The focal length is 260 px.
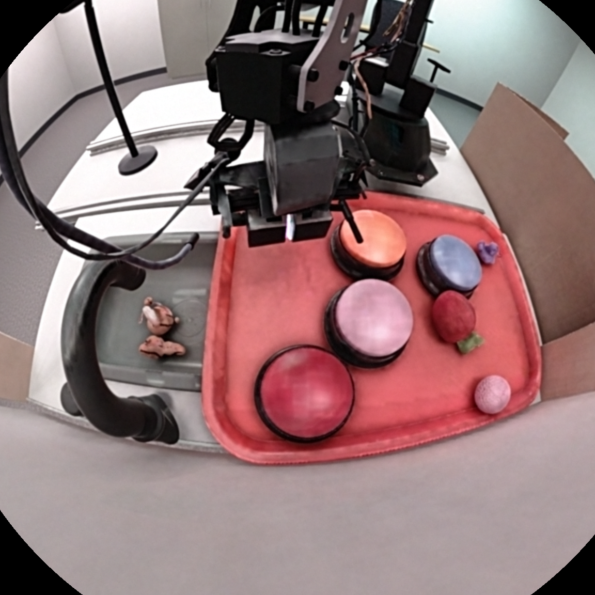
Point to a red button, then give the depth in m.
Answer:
[302,401], 0.180 m

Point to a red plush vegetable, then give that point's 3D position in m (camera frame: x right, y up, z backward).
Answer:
(461, 325), at (0.159, -0.027, -0.215)

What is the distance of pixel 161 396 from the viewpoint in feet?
0.704

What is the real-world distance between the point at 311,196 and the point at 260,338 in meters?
0.159

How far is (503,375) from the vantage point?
0.777 ft

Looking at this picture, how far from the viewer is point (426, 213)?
1.068 ft

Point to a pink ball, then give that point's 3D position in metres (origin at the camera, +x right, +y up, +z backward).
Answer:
(486, 400), at (0.189, -0.105, -0.197)

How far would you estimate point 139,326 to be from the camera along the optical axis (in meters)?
0.301

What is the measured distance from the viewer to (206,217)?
0.994ft

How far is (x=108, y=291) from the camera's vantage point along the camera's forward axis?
302mm

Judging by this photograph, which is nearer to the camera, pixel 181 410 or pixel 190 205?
pixel 181 410

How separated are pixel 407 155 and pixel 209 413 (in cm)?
36.9

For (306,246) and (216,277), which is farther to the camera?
(306,246)

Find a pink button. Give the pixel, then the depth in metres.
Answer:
(379, 311), 0.213 metres

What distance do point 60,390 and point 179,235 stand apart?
244 millimetres

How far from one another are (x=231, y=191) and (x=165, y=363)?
237mm

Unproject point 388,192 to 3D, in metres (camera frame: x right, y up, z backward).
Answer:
(0.128, 0.149, -0.331)

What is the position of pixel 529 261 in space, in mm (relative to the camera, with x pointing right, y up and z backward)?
(388, 59, -307)

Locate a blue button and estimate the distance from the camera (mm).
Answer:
(452,265), 245 mm

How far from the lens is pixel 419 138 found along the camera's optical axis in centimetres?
25.9

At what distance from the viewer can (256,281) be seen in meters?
0.264

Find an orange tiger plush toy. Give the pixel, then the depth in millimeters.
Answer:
(162,318), 275 millimeters

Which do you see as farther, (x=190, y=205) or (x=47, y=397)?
(x=190, y=205)
